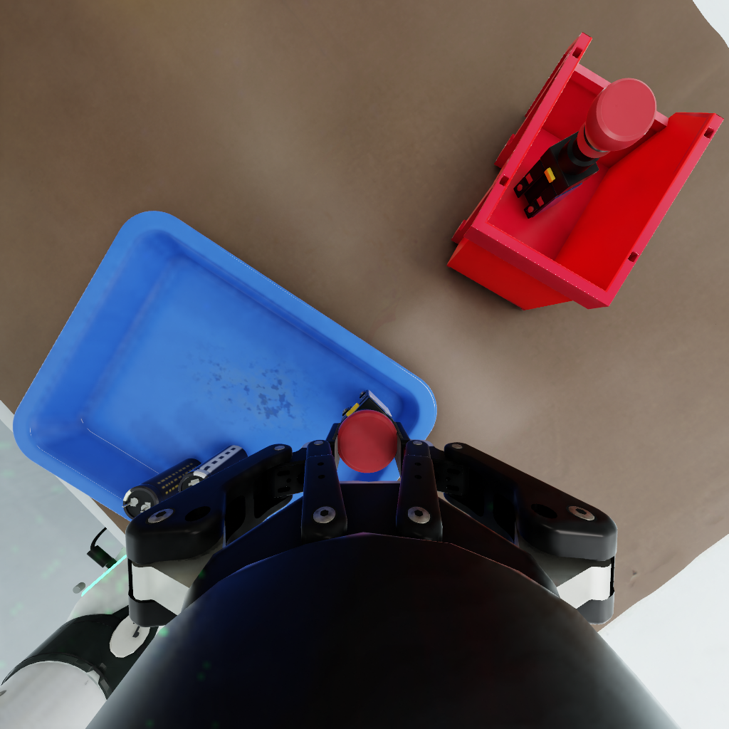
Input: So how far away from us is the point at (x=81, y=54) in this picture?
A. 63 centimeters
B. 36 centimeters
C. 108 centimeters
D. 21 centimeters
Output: D
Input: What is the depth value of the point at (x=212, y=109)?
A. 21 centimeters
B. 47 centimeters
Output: A
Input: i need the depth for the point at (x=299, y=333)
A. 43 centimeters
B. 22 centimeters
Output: B
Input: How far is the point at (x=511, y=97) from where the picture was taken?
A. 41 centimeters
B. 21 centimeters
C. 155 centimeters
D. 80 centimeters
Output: B
